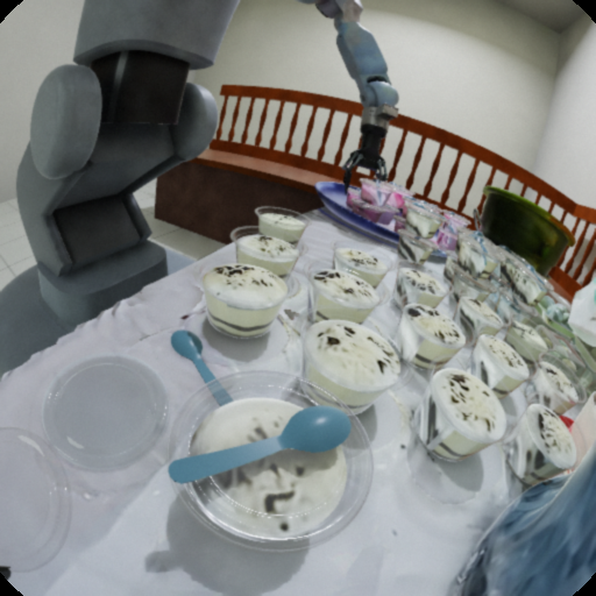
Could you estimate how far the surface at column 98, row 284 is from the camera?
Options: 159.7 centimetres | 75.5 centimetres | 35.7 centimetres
35.7 centimetres
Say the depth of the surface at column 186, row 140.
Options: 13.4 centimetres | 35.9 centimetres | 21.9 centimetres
35.9 centimetres
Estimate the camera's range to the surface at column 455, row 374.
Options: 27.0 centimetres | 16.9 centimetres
16.9 centimetres
